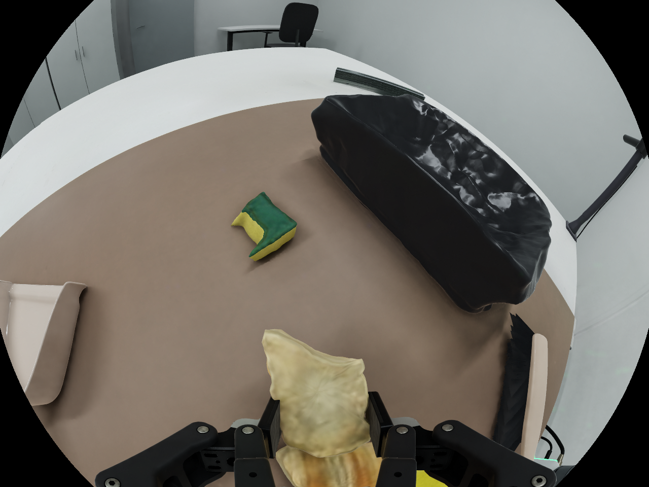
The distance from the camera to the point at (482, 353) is twenty-one centimetres.
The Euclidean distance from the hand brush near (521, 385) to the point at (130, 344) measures forty-two centimetres.
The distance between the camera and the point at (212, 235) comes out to twenty-four centimetres.
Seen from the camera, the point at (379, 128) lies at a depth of thirty-two centimetres.
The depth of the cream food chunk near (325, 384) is eleven centimetres.
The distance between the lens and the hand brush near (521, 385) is sixteen centimetres.
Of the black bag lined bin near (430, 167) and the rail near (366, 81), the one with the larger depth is the rail.
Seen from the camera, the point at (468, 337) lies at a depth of twenty-two centimetres.
